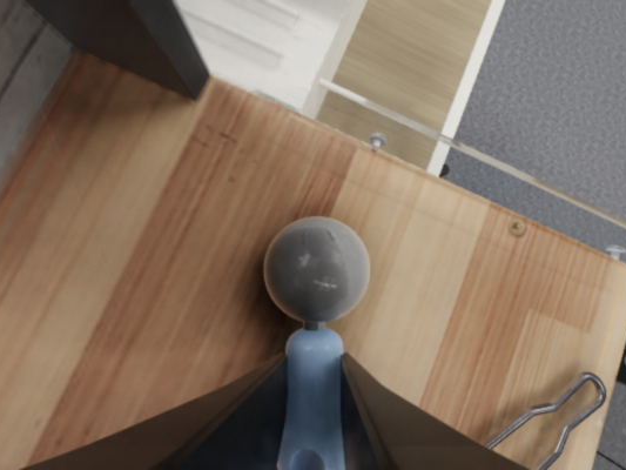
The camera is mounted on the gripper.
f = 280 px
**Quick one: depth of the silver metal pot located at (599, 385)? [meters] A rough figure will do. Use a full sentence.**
The distance between the lens and the silver metal pot located at (599, 385) is 0.10 meters.

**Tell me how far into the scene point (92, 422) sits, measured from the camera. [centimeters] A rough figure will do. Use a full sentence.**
From the lens, point (92, 422) is about 10 centimeters away.

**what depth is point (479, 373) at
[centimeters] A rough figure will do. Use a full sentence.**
Point (479, 373) is at a depth of 11 centimeters.

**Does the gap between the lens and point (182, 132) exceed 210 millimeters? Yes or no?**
no

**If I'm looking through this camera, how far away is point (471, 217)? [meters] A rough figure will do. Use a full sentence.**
The camera sees point (471, 217) at a depth of 0.11 meters.

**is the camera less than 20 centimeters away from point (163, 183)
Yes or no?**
yes

